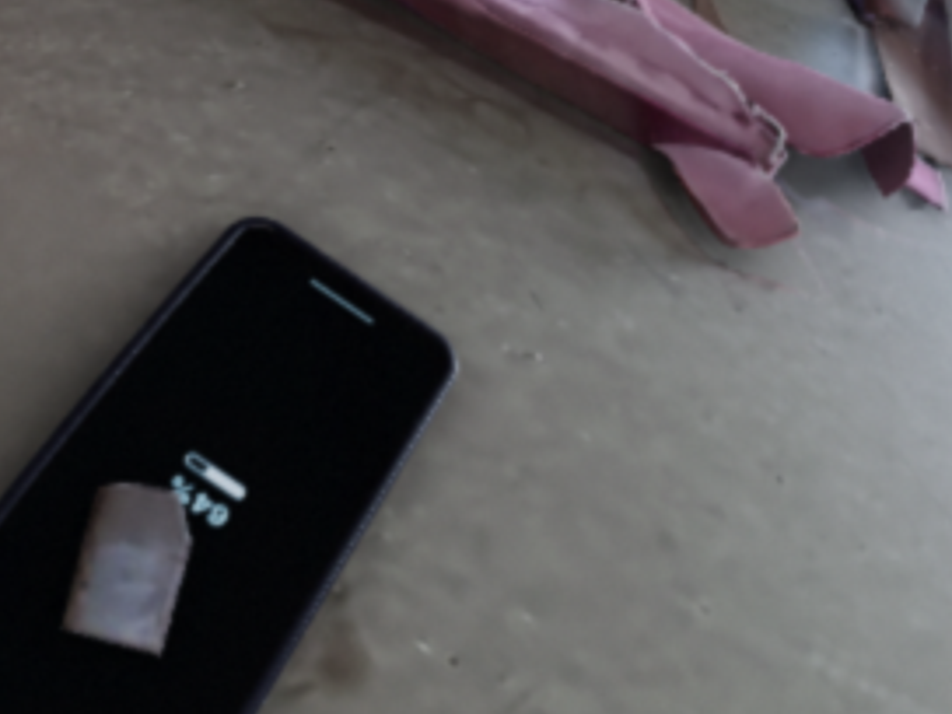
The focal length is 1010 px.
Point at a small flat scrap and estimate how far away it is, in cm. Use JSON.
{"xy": [124, 558], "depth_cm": 23.3}
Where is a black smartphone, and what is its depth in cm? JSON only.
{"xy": [236, 362], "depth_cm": 27.9}
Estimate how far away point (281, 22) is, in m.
0.363
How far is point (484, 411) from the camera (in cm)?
31.9
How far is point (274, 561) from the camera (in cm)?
25.7
